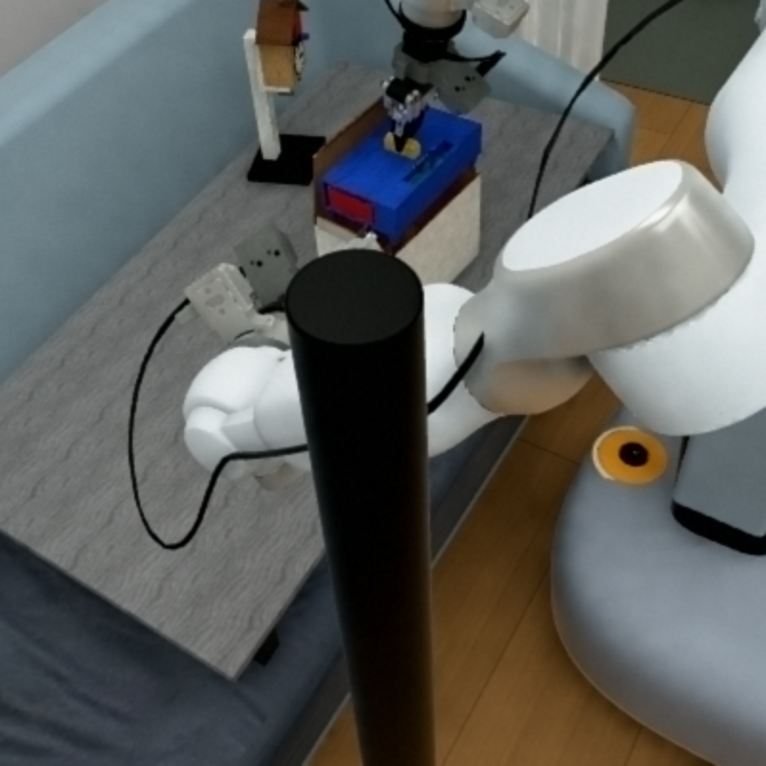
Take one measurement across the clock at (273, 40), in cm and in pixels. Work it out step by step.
Actual span ≈ 6.6 cm
Opposite edges: (255, 40), (302, 40)
Apparent span = 302 - 255 = 47 px
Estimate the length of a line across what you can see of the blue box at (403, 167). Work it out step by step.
Actual span ≈ 11.5 cm
Opposite edges: (370, 134), (435, 199)
Apparent span = √((435 - 370)² + (199 - 134)²) = 92 px
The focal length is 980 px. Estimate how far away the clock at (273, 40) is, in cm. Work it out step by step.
Depth = focal length × actual span / apparent span = 980 × 6.6 / 47 = 137.6 cm
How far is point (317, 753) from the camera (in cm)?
146.7
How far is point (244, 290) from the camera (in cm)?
77.8
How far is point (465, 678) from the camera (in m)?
1.516
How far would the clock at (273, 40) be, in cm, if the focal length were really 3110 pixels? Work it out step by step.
Depth = focal length × actual span / apparent span = 3110 × 6.6 / 47 = 436.7 cm
